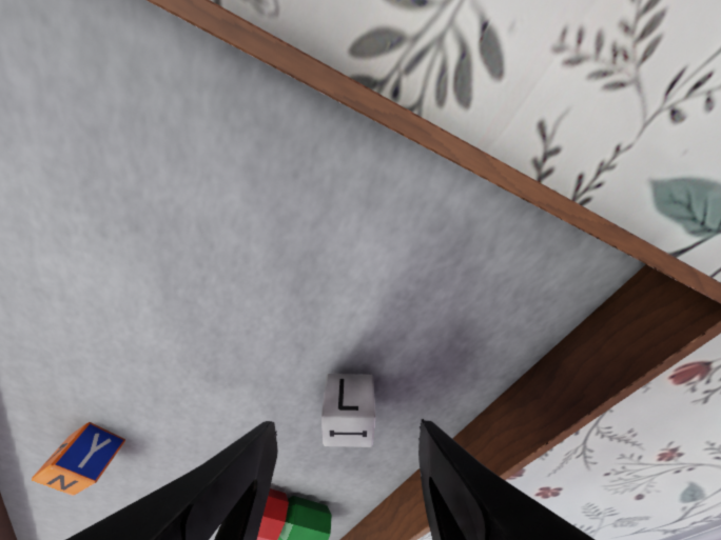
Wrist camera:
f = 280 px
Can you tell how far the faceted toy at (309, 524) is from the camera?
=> Around 16.2 cm.
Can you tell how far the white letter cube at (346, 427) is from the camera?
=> Around 10.4 cm.
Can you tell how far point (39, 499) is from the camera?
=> Around 17.4 cm.
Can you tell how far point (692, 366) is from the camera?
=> Around 12.7 cm.
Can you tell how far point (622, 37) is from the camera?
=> Around 6.8 cm.
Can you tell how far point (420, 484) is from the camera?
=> Around 15.3 cm.
